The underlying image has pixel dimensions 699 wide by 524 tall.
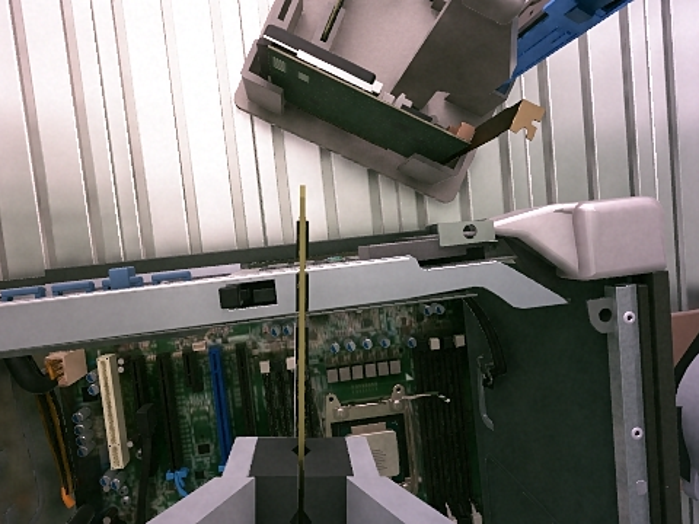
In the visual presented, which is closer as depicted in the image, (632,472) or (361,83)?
(632,472)

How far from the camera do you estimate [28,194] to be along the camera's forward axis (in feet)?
0.87

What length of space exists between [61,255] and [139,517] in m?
0.21

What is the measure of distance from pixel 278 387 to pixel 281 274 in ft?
0.56

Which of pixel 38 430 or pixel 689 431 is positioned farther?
pixel 689 431

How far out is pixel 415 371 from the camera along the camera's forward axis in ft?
0.98

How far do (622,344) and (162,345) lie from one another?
0.28m

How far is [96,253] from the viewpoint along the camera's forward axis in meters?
0.28

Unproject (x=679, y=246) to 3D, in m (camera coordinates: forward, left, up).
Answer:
(0.373, -0.305, 0.014)

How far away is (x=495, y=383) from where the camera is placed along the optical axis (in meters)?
0.28

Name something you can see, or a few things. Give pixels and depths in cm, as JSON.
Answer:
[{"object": "ram stick", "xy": [300, 341], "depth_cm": 7.3}]

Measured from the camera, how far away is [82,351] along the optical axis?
252 millimetres

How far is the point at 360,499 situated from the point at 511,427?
24.3 centimetres

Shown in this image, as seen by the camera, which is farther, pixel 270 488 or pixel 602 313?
pixel 602 313

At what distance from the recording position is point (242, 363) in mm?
276

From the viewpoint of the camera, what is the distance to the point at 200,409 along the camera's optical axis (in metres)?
0.27

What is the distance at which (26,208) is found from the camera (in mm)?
266

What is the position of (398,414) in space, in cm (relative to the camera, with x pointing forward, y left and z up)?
(30.2, -3.8, -12.6)
